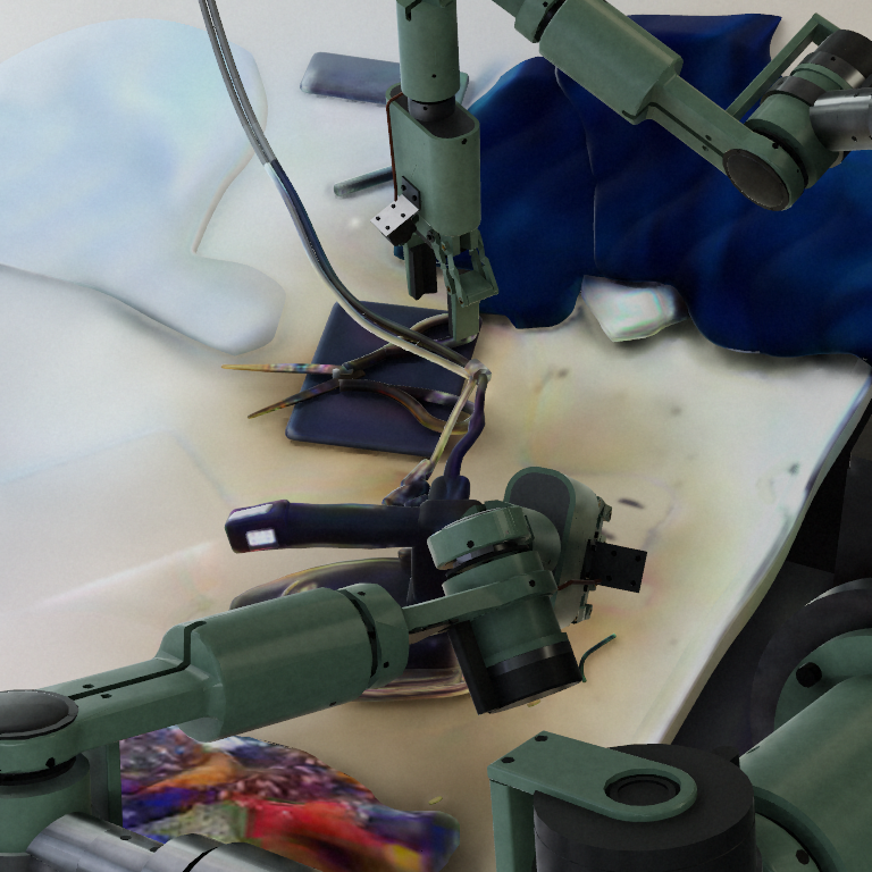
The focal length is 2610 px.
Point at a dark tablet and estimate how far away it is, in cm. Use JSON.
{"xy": [352, 414], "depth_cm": 212.5}
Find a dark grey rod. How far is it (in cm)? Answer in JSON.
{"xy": [359, 183], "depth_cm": 240.4}
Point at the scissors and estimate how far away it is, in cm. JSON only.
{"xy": [343, 375], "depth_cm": 215.9}
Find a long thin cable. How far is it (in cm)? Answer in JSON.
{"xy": [300, 223], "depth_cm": 209.1}
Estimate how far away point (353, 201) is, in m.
2.396
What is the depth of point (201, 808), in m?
1.640
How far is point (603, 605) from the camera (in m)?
1.953
